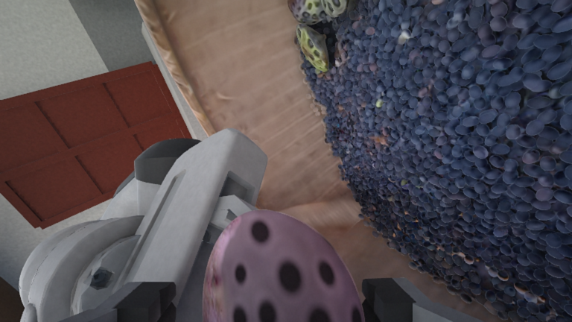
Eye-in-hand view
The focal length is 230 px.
Prompt: Point (546, 285) is further than point (248, 179) by how much in inches?
Response: 5

Prompt: Tell me by how much point (325, 139) is farther from the camera than point (325, 321). I need it in inches.
Response: 20

Prompt: I need the actual distance from point (570, 100) to point (248, 179), not the on-screen one. I need it in inches.
Response: 11

Prompt: Depth estimate for point (271, 219), please. I need it in inches.
Response: 3

Prompt: From where this photo was taken, how far away is point (570, 100) in inches?
Response: 8

Prompt: Estimate, in the real 3D scene, the distance from point (546, 285) to point (271, 219). I need it in inches.
Response: 15

